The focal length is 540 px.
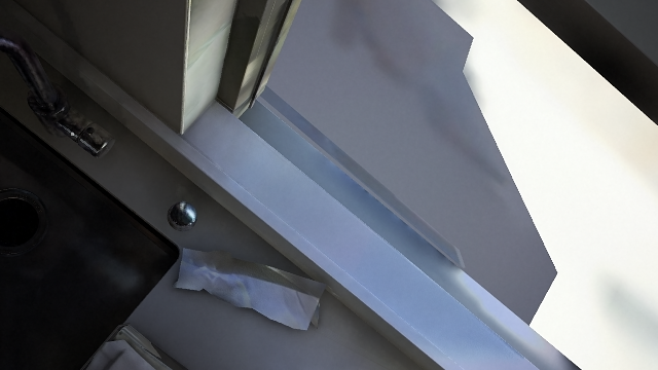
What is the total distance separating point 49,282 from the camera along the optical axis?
3.191 feet

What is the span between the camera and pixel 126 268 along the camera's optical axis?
3.300 feet

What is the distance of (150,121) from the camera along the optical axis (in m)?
0.81

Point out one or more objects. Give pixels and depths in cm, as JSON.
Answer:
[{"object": "plastic bag", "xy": [252, 281], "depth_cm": 86.3}, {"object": "faucet spout", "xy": [28, 60], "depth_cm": 62.7}, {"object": "shiny metal cylinder", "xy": [184, 216], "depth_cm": 83.4}]

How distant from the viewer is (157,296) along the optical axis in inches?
33.83

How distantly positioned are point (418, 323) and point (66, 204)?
26.48 inches

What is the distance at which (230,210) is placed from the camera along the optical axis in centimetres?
90.1

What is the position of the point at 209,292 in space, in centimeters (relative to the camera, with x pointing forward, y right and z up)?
(87.9, -19.4, -17.4)

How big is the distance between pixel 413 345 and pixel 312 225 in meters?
0.25

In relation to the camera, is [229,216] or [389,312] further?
[229,216]

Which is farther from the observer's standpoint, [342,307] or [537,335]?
[537,335]

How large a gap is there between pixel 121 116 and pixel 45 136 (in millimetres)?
127

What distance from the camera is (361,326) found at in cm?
93.9

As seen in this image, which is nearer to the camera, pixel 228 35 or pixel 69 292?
pixel 228 35

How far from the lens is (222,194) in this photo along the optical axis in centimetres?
85.3

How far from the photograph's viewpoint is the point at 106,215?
1014mm

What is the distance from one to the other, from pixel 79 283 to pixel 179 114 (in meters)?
0.44

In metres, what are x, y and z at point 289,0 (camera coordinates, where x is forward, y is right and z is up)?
(0.630, -0.046, 0.215)
